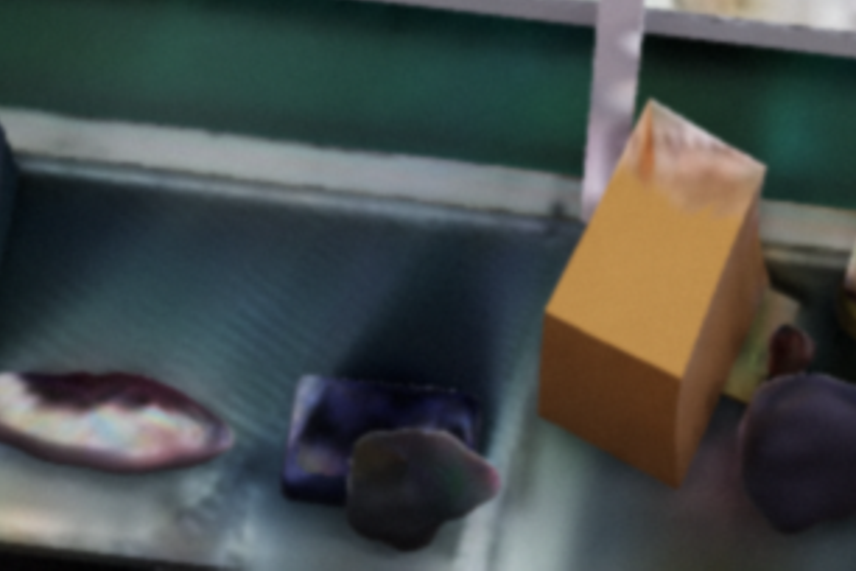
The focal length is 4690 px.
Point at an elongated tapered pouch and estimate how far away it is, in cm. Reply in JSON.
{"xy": [155, 412], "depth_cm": 456.2}
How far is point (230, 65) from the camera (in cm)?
477.8
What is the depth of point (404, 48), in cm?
479.9
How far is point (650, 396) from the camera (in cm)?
440.3
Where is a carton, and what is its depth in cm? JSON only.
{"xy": [655, 239], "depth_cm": 440.1}
